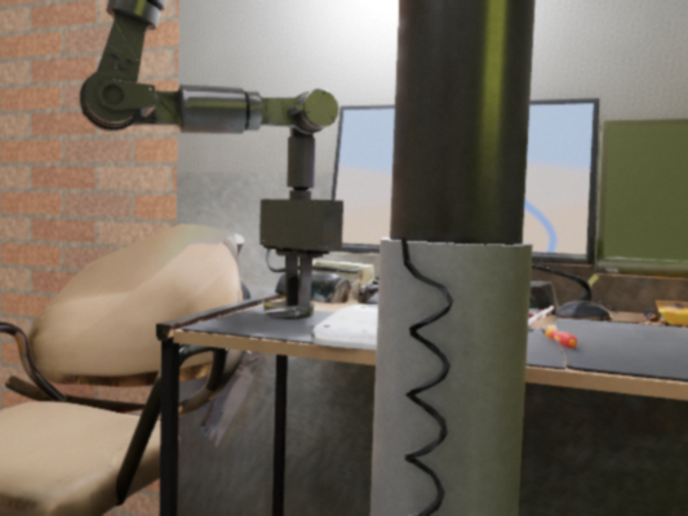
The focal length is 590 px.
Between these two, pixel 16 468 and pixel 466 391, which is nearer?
pixel 466 391

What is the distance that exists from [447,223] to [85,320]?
46.86 inches

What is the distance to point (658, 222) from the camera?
1092mm

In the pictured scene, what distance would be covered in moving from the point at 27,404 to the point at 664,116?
4.780ft

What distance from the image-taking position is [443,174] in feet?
1.854

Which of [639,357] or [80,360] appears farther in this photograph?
[80,360]

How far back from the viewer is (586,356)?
30.59 inches

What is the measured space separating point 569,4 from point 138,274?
3.762 feet

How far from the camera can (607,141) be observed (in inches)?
44.92

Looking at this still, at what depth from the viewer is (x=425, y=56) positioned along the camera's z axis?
1.870ft

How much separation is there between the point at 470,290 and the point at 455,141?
14.2cm

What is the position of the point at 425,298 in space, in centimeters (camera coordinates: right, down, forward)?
(7.8, 3.9, 56.8)

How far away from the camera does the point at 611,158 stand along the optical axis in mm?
1133

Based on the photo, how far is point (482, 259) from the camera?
55.6 centimetres

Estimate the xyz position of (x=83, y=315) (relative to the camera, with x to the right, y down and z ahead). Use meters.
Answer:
(-0.656, 0.145, 1.487)

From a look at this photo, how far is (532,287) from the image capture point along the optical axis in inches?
43.68

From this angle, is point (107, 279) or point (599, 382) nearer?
point (599, 382)
